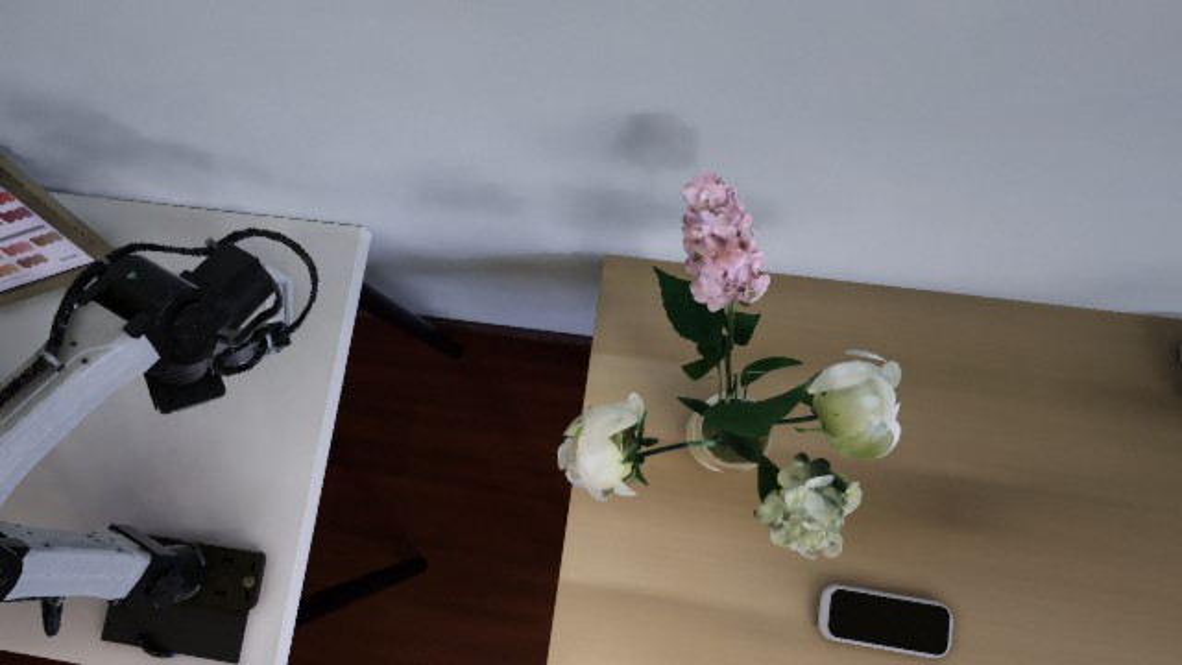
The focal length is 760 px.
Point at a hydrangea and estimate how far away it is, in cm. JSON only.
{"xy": [822, 503], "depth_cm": 63.0}
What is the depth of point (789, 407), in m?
0.65
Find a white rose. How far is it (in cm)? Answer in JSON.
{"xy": [615, 446], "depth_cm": 70.5}
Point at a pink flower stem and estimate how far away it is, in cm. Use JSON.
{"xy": [741, 263], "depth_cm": 58.0}
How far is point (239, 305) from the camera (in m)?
0.75
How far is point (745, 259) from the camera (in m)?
0.58
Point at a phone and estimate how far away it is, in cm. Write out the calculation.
Location: (918, 630)
Edge pixels: (818, 609), (950, 632)
Apparent span = sqrt((950 - 818)^2 + (632 - 609)^2) = 134 px
Real span ≈ 14.9 cm
Depth = focal length * real span / apparent span = 760 * 14.9 / 134 = 84.5 cm
